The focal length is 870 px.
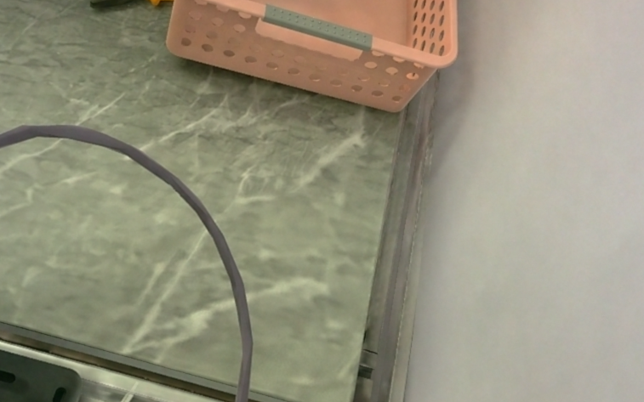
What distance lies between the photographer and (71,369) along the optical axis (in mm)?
514

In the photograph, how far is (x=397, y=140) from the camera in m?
0.71

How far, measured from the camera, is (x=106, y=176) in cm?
60.2

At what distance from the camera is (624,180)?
0.36 metres

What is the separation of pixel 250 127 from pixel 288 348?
0.573 feet

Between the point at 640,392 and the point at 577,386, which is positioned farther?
the point at 577,386

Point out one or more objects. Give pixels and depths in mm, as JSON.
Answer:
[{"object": "pink plastic basket", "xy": [328, 8], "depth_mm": 711}]

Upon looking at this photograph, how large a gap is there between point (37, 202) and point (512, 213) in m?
0.31

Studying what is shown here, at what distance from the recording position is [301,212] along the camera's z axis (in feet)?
2.05

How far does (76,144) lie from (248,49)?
141 millimetres

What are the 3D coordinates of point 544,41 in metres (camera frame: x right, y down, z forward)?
(0.132, -0.095, 0.514)

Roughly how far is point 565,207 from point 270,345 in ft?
0.75

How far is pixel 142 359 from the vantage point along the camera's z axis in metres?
0.54

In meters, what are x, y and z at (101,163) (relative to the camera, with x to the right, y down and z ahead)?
(-0.155, -0.026, 0.606)

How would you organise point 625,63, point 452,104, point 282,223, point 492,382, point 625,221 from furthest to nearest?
point 452,104, point 282,223, point 492,382, point 625,63, point 625,221

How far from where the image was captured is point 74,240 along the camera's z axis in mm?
572

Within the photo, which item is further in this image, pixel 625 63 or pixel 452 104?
pixel 452 104

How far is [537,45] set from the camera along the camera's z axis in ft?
1.73
